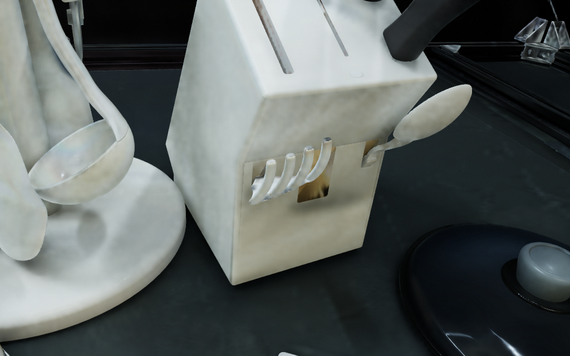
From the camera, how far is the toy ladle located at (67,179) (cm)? 17.5 cm
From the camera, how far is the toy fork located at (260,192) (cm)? 13.4 cm
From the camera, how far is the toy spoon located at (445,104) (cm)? 15.9 cm
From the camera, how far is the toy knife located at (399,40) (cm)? 15.9 cm
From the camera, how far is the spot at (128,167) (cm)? 19.5 cm
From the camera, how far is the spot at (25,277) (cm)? 18.7 cm
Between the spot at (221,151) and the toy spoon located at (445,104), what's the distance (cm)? 8.7 cm
